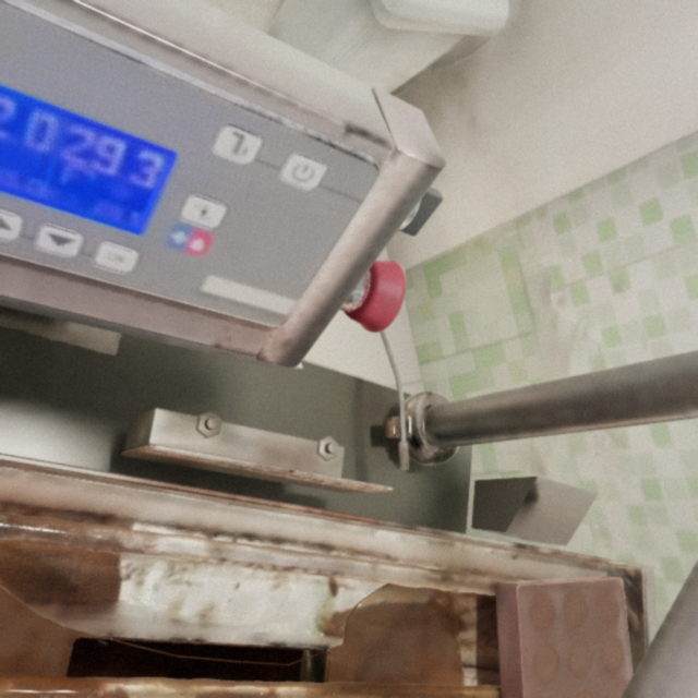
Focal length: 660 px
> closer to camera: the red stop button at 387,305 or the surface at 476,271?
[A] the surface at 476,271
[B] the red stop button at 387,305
[B] the red stop button at 387,305
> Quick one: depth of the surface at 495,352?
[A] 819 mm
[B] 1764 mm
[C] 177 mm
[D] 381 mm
[B] 1764 mm
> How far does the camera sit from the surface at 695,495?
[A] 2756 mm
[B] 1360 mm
[B] 1360 mm
